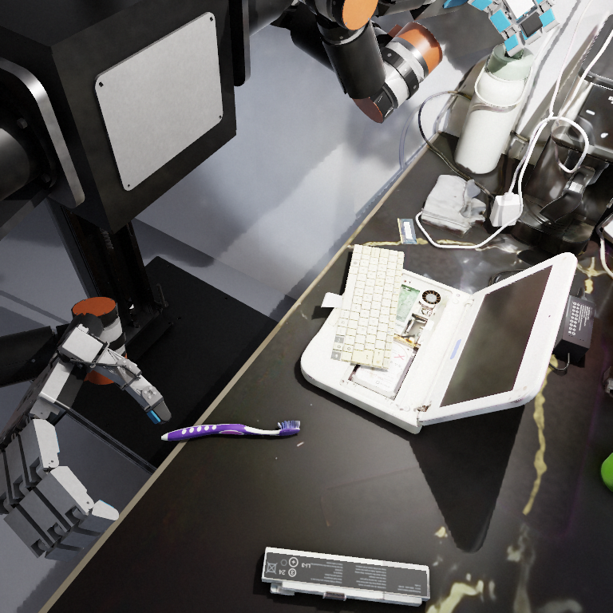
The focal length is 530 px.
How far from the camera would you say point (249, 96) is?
147.4 cm

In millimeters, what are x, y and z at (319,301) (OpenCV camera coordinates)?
(23, -9, 914)

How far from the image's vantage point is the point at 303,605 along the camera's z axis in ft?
2.081

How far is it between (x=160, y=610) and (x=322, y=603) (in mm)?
191

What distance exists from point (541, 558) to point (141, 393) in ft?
1.805

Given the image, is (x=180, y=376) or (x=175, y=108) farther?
(x=180, y=376)

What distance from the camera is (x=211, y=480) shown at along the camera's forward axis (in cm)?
71.9

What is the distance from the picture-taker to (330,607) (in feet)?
2.082

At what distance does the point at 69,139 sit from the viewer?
2.186 feet

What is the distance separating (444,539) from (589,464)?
9.80 inches

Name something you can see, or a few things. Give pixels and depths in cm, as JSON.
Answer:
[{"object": "grey cloth", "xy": [457, 205], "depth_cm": 105.5}, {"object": "cream laptop keyboard", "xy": [365, 326], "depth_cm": 85.4}, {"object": "hard drive", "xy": [396, 376], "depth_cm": 81.0}, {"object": "white laptop", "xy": [454, 326], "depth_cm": 86.2}]

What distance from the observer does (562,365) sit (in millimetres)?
858

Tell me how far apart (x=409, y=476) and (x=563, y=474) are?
22.0 cm

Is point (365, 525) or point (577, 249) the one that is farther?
point (577, 249)

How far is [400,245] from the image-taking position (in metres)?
1.005

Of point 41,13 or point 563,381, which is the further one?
point 563,381

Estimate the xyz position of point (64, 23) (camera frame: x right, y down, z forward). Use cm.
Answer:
(-27.0, -31.6, 59.2)

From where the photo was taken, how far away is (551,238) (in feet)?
3.219
